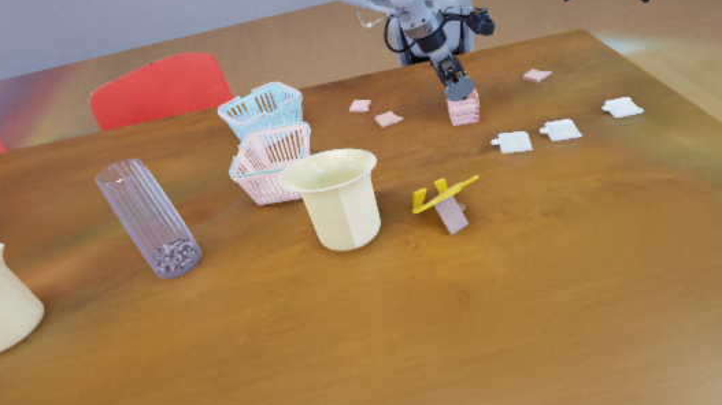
Find the distance between the transparent vase located at (122, 184) and the camera. about 64.2 centimetres
distance from the blue basket located at (241, 132) to the transparent vase located at (122, 184)? about 36.8 centimetres
